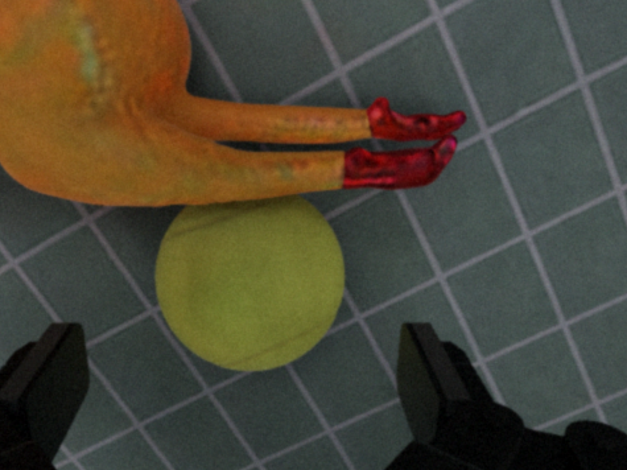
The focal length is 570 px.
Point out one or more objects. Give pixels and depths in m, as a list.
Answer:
- yellow tennis ball [239,302]: 0.171 m
- orange rubber chicken [78,102]: 0.152 m

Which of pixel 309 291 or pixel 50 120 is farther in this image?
pixel 309 291

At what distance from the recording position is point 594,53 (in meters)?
0.221

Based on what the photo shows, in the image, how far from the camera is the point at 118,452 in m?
0.266

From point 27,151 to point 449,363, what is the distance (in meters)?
0.123

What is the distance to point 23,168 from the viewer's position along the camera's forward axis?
0.155m

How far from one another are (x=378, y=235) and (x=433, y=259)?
0.086 ft

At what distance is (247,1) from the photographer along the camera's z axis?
0.675 feet

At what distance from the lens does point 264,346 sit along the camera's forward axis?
7.02 inches

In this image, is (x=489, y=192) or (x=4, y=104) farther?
(x=489, y=192)

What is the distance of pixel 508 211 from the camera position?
0.239m

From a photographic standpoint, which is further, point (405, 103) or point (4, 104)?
point (405, 103)

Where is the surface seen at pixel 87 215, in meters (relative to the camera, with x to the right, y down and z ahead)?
(-0.092, -0.008, 0.227)

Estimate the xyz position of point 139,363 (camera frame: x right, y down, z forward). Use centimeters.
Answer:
(-7.8, 5.8, 25.1)

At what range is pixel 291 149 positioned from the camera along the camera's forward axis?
22.4 centimetres

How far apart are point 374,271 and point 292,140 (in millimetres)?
75

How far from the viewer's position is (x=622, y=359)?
0.874 ft

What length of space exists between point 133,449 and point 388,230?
0.160 metres
